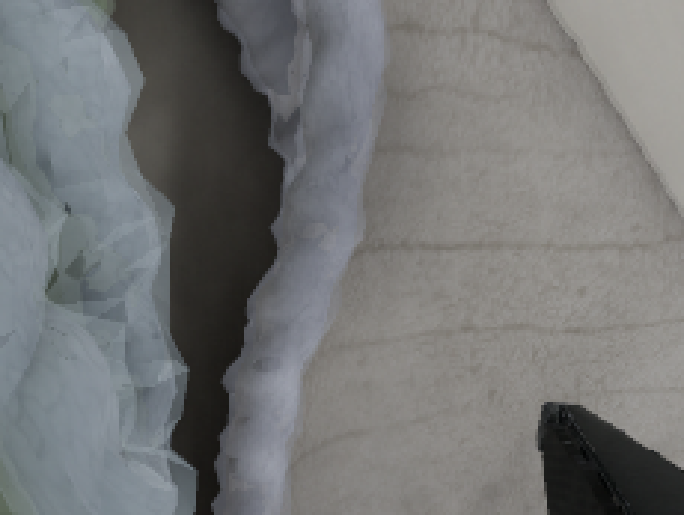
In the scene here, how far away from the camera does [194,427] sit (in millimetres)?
136

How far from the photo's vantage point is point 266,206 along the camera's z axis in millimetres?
139

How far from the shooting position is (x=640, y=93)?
0.194 meters

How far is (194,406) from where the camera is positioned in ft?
0.444

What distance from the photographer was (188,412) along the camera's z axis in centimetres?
13.5

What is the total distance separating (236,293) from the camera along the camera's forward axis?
13.8cm

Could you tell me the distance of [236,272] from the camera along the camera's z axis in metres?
0.137

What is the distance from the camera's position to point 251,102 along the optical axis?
0.135 meters

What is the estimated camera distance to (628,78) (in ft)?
0.625
